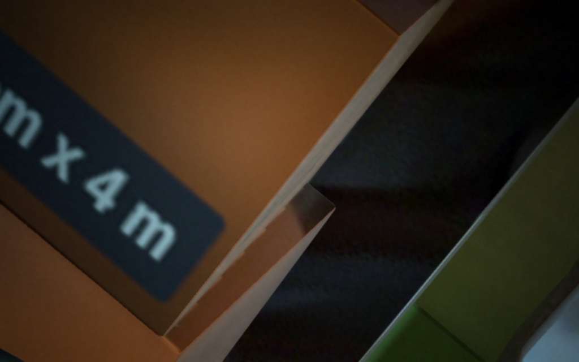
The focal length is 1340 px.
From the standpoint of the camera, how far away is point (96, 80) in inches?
9.76

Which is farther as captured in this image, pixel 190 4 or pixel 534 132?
pixel 534 132

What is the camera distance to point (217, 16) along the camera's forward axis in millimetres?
236

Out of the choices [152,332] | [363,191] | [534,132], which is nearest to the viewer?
[152,332]

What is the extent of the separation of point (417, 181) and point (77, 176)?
0.333 ft

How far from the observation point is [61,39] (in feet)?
0.812

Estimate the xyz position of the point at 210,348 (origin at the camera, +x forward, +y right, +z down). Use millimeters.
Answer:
(306, -18, 38)

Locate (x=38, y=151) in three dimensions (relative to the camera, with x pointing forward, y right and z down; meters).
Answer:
(0.257, -0.048, -0.006)

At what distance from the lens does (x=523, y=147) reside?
1.030ft

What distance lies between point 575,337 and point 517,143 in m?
0.050

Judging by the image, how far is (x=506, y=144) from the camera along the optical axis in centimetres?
31.5

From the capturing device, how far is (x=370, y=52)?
0.751ft

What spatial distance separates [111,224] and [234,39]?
0.046 m

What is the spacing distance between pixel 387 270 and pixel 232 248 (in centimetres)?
9.6

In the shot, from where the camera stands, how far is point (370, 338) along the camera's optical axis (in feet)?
1.137

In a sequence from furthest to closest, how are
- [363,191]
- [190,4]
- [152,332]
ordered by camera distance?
[363,191] → [152,332] → [190,4]

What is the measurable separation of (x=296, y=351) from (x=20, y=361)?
0.130 m

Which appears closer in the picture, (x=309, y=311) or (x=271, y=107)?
(x=271, y=107)

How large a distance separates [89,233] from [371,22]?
7.1cm

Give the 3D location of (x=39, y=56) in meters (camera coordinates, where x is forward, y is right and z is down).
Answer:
(0.250, -0.047, -0.023)

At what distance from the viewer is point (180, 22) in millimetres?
239

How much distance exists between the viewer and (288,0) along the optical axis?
9.09 inches

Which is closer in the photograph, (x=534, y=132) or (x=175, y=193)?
(x=175, y=193)
